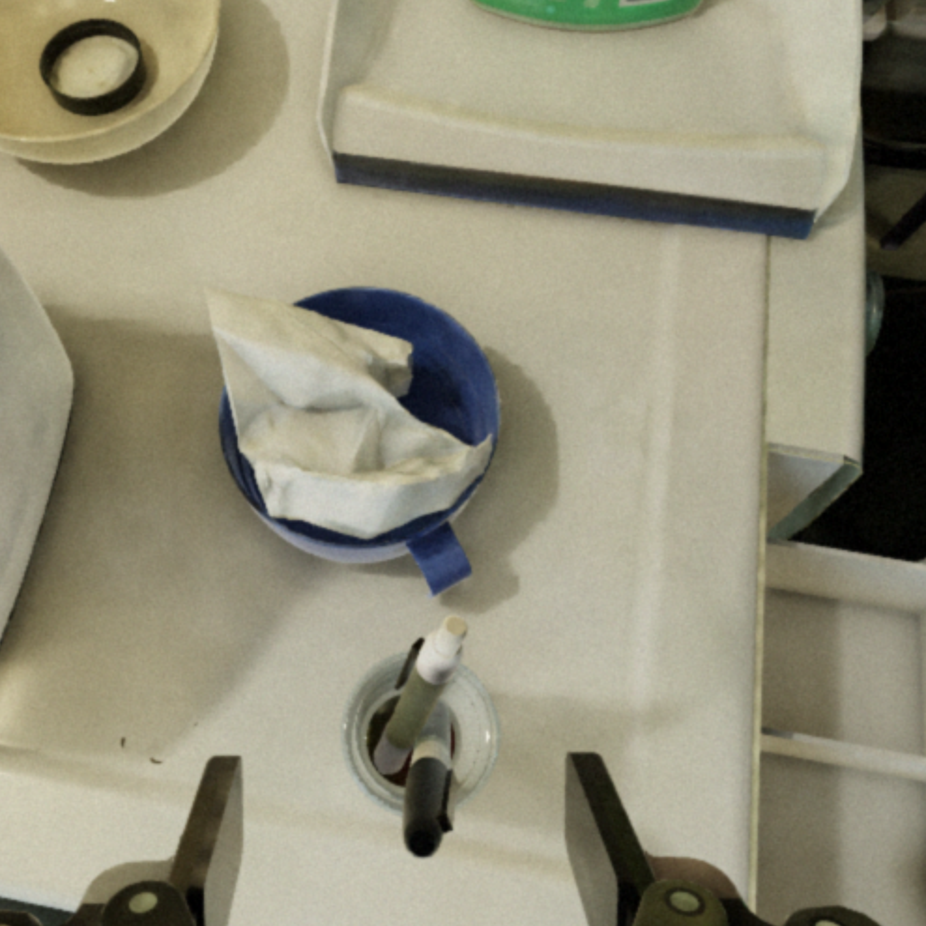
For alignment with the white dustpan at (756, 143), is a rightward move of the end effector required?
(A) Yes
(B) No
(A) Yes
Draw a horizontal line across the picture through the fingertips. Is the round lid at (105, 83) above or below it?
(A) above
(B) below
(A) above
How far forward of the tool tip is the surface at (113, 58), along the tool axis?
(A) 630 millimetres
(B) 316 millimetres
(B) 316 millimetres
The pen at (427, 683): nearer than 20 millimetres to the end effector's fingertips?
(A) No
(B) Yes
(A) No
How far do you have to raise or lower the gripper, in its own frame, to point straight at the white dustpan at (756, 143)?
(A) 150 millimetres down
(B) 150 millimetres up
(B) 150 millimetres up
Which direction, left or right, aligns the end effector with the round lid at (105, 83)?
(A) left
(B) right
(A) left
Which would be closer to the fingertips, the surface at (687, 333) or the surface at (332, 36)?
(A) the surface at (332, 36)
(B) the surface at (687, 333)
(B) the surface at (687, 333)
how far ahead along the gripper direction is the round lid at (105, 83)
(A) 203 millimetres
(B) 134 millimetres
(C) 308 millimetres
(C) 308 millimetres
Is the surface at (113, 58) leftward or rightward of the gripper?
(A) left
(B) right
(A) left
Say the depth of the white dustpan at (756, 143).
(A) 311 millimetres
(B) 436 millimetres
(B) 436 millimetres
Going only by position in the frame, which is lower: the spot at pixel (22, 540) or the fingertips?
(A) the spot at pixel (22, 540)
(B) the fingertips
(B) the fingertips
